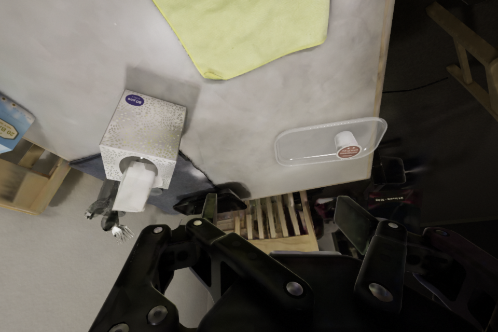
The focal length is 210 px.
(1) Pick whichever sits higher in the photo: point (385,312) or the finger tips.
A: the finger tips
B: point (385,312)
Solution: A
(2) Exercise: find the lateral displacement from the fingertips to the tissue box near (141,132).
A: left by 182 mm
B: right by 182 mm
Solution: A
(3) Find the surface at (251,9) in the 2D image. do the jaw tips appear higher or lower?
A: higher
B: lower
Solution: B
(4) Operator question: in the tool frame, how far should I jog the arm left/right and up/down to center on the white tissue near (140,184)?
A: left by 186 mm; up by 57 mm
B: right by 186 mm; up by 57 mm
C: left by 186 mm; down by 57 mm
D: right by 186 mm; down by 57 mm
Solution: C
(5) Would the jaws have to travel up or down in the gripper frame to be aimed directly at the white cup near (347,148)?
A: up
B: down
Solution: B
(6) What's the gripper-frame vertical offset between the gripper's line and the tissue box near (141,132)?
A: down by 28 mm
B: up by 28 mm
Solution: B
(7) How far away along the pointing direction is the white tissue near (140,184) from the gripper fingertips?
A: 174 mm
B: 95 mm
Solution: A
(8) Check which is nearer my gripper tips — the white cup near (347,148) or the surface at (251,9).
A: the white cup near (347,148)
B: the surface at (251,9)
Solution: B
